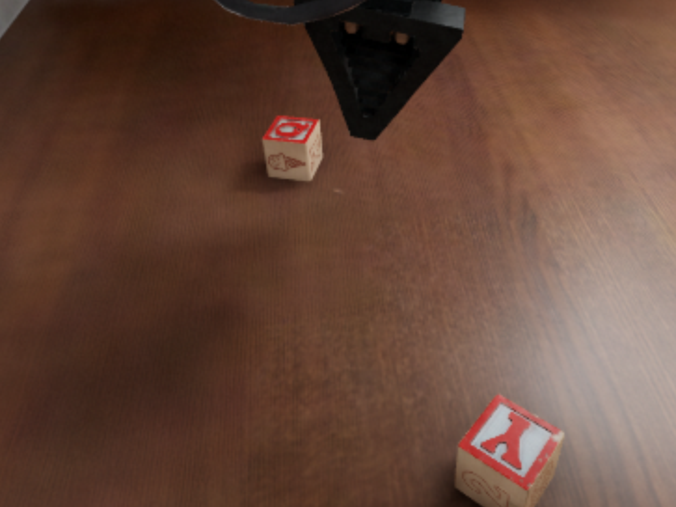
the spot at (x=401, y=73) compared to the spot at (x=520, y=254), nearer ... the spot at (x=401, y=73)
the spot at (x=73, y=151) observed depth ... 47.9 centimetres
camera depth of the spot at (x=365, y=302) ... 35.2 centimetres
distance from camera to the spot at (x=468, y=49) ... 56.4 centimetres
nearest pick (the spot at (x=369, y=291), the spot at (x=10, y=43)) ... the spot at (x=369, y=291)
